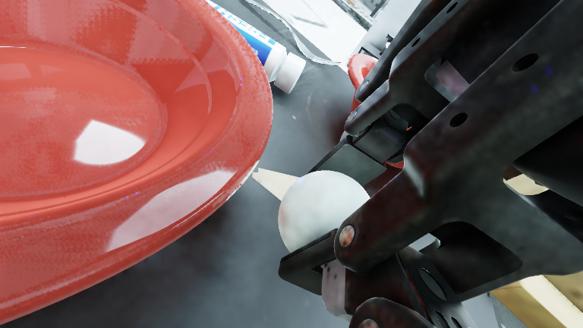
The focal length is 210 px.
please estimate depth for the spot at pixel <3, 162>
Tell me briefly.
=> Roughly 79 mm from the viewpoint.
distance from camera to the white cap at <294, 68>? Tell me briefly.
=> Maybe 179 mm.
Could you figure out which of the spot at pixel <263, 26> and the spot at pixel <297, 106> is farther away? Answer in a sentence.
=> I think the spot at pixel <263, 26>.
Camera-to-metal fork at <322, 61> range? Answer in a sentence.
=> It's 288 mm away.
Quick one: depth of the spot at pixel <196, 83>? Tell me briefly.
=> Around 118 mm.
What's the camera's distance to the spot at pixel <250, 206>? Answer in a sentence.
=> Its depth is about 121 mm.
How much distance separates the camera from the spot at pixel <231, 160>? Tell me briefly.
=> About 71 mm from the camera.
Estimate depth: the spot at pixel <299, 214>. Tell me briefly.
=> 73 mm.
